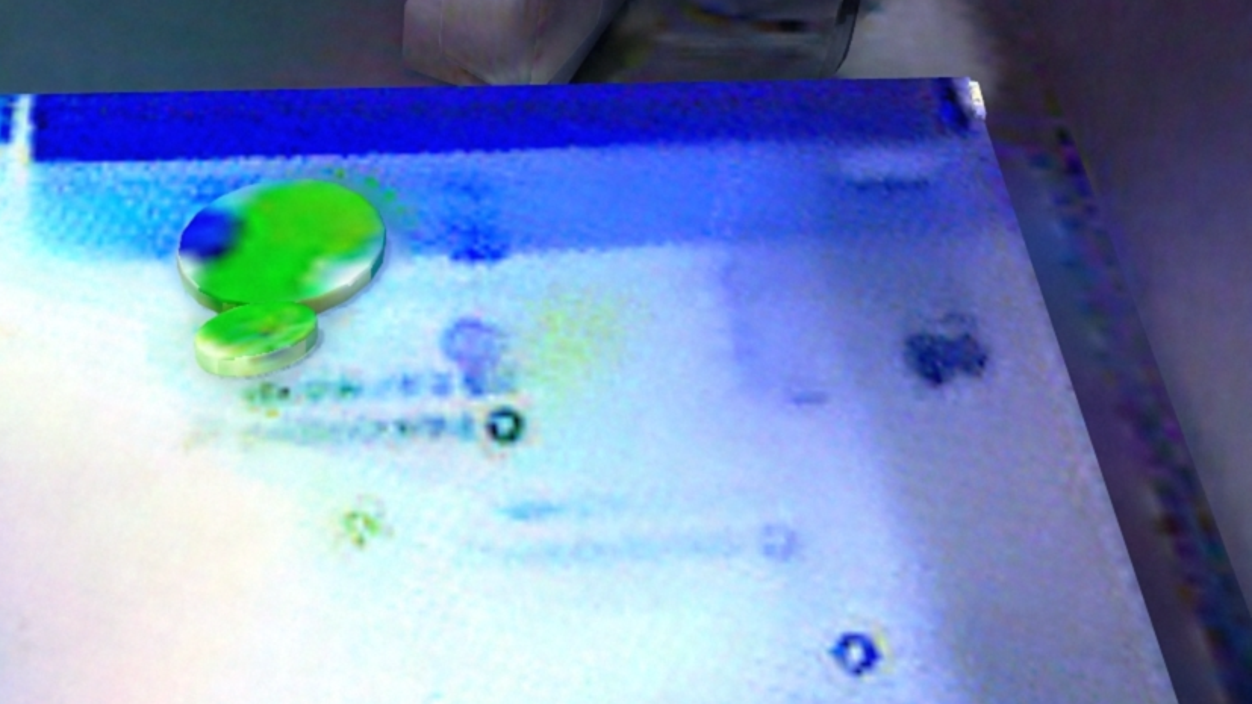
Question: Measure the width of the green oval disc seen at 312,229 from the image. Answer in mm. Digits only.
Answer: 51

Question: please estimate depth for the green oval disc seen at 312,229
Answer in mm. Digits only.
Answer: 456

